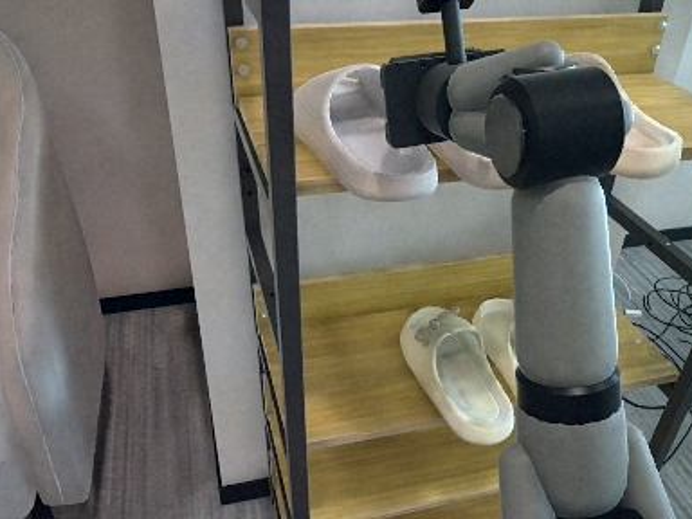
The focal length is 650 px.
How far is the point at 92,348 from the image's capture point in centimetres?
130.1

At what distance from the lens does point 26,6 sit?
52.24 inches

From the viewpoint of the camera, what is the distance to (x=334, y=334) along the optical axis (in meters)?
1.003

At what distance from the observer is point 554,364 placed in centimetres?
37.8

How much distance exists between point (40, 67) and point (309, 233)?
798mm

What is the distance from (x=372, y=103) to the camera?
2.411ft

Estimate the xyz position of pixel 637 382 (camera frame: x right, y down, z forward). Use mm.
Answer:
(420, 178, 925)

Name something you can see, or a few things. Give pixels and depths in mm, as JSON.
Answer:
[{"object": "cream slipper", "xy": [469, 381], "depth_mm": 884}]

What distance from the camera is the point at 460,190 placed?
1.015 m

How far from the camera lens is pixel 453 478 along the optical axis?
1.005 metres

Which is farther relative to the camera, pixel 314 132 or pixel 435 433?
pixel 435 433

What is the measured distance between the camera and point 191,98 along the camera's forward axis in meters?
0.838

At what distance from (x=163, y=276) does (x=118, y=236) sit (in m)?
0.165

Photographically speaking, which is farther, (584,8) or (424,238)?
(424,238)

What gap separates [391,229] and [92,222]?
0.916 meters

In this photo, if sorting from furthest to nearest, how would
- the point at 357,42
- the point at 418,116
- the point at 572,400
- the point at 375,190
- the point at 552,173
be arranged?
1. the point at 357,42
2. the point at 375,190
3. the point at 418,116
4. the point at 572,400
5. the point at 552,173

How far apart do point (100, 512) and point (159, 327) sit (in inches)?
21.62

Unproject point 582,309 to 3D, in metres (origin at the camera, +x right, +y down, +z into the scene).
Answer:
(0.135, 0.028, 0.366)
